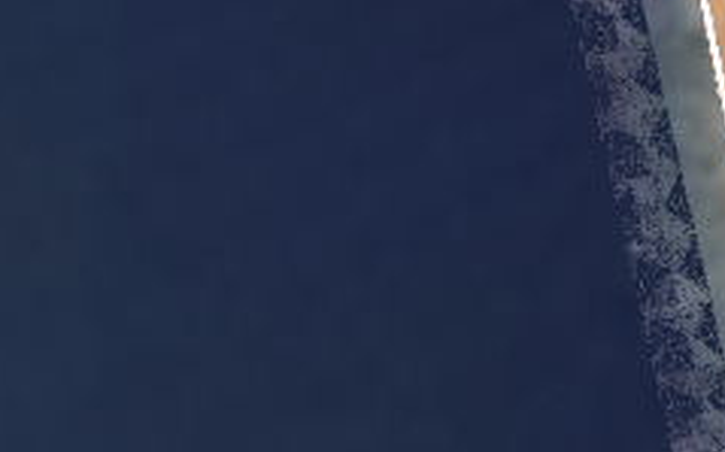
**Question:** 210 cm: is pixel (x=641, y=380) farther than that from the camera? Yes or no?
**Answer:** yes

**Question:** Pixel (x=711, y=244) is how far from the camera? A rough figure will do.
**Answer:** 299 cm

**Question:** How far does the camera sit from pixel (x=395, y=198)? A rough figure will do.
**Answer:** 306 cm

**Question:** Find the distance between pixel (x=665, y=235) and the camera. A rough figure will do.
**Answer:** 300 cm

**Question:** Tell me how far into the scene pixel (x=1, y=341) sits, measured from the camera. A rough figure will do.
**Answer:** 311 cm

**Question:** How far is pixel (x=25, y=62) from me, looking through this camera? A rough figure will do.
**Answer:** 316 cm

